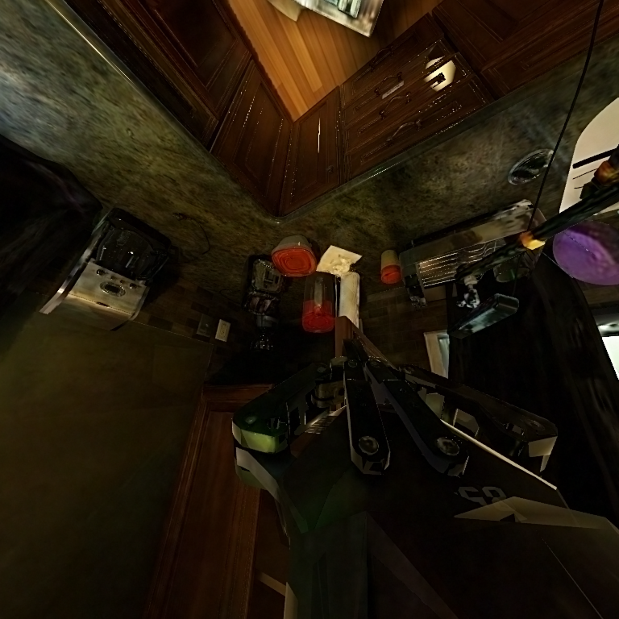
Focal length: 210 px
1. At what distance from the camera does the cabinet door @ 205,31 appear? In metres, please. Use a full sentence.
The cabinet door @ 205,31 sits 0.68 metres from the camera.
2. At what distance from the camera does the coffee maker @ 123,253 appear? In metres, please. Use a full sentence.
The coffee maker @ 123,253 sits 0.70 metres from the camera.
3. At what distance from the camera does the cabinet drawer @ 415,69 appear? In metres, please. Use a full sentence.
The cabinet drawer @ 415,69 sits 0.71 metres from the camera.
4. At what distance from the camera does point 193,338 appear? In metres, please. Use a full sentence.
Point 193,338 sits 1.07 metres from the camera.
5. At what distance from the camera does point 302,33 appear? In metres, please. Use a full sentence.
Point 302,33 sits 0.92 metres from the camera.
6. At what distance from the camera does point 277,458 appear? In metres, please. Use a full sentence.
Point 277,458 sits 0.07 metres from the camera.
